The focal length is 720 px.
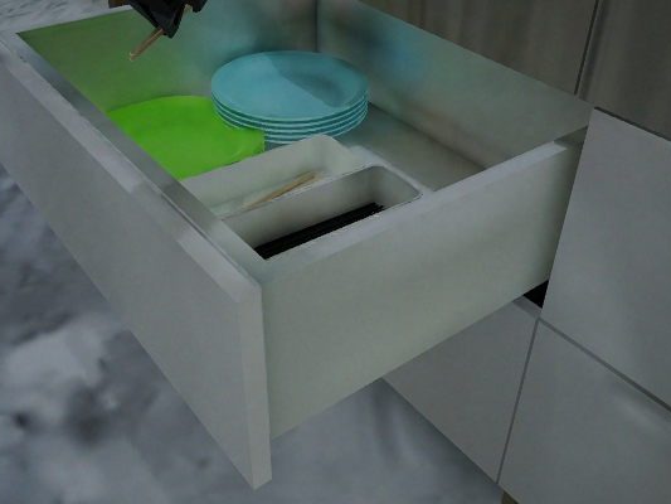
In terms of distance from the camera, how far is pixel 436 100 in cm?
95.4

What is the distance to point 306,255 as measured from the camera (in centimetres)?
52.0

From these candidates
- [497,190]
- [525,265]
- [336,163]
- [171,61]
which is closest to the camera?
[497,190]

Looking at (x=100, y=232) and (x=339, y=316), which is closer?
(x=339, y=316)

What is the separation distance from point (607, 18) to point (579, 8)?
27mm

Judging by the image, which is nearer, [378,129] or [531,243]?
[531,243]

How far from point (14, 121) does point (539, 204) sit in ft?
1.843

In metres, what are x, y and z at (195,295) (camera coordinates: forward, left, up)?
(0.513, 0.099, -0.031)

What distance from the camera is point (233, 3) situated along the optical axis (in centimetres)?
100.2

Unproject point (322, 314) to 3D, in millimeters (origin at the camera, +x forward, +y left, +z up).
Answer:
(551, 10, -48)

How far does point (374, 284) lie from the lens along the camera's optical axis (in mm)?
572

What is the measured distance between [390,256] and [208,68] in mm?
576

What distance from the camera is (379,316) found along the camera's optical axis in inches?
23.63

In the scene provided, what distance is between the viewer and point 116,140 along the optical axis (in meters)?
0.648

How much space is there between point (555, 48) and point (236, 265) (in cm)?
32.8

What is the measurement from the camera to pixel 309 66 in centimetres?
106.1

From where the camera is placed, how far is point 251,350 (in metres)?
0.485
